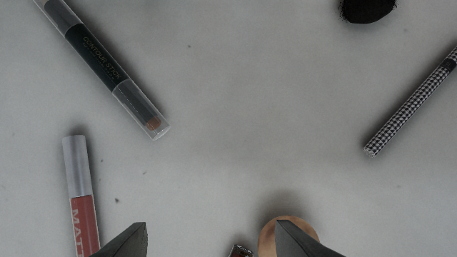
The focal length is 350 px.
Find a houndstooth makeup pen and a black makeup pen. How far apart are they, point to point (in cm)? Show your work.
Houndstooth makeup pen: pixel (429, 83), depth ≈ 25.2 cm
Black makeup pen: pixel (89, 46), depth ≈ 23.3 cm
Difference across the image ≈ 23.8 cm
Depth difference = 25.2 − 23.3 = 1.9 cm
Straight-line distance = √(difference across the image² + depth difference²) = √(23.8² + 1.9²) = 23.9 cm
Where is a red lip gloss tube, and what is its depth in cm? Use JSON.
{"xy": [83, 245], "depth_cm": 21.7}
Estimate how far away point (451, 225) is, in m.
0.248
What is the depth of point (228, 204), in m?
0.241
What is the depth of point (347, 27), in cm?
26.5
